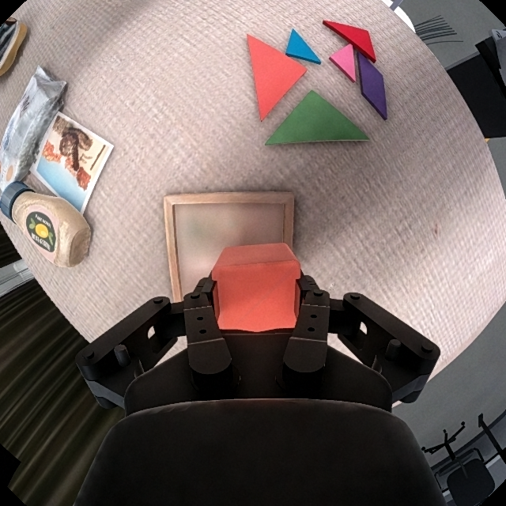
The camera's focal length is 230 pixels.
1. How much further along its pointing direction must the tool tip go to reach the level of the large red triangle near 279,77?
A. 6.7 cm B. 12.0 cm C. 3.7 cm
A. 6.7 cm
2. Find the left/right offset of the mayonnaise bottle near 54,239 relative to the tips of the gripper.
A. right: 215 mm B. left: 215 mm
B. left: 215 mm
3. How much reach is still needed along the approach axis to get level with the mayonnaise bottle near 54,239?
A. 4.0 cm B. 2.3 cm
A. 4.0 cm
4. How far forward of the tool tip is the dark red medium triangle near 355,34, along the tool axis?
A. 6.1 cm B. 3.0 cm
A. 6.1 cm
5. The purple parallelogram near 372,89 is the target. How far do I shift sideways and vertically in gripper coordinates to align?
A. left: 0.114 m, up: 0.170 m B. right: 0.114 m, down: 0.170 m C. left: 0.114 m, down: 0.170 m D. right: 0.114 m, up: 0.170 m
D. right: 0.114 m, up: 0.170 m
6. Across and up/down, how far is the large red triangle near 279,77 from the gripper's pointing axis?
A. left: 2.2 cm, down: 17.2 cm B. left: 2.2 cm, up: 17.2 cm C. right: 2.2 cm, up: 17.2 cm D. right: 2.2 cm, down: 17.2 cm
C. right: 2.2 cm, up: 17.2 cm
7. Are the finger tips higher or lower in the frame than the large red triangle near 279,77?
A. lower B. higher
A. lower
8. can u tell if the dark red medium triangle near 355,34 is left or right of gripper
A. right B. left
A. right
